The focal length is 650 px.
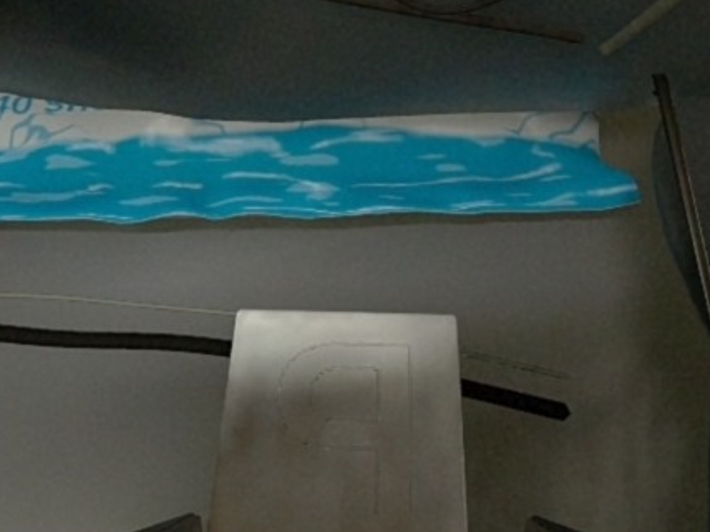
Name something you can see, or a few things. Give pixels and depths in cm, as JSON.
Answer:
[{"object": "white block", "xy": [384, 464], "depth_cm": 14.1}]

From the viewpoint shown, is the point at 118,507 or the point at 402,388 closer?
the point at 402,388

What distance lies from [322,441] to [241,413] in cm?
1.9

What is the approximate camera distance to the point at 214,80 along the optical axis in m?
0.173

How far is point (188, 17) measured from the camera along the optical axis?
0.487 feet

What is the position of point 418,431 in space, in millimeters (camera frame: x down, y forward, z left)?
(35, 144, -14)

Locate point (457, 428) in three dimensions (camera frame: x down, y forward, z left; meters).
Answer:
(0.035, 0.144, -0.022)

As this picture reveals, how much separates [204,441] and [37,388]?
0.048m

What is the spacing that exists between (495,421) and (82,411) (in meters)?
0.115

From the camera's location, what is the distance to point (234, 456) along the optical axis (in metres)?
0.142

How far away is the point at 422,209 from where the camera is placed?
7.62 inches

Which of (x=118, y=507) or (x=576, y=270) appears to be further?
(x=576, y=270)

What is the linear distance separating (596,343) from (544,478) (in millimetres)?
41

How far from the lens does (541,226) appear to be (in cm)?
21.0

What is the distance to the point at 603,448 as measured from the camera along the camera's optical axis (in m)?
0.187

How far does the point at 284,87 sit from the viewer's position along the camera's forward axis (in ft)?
0.565

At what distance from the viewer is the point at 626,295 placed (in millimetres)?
197

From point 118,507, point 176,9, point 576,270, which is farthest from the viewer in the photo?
point 576,270
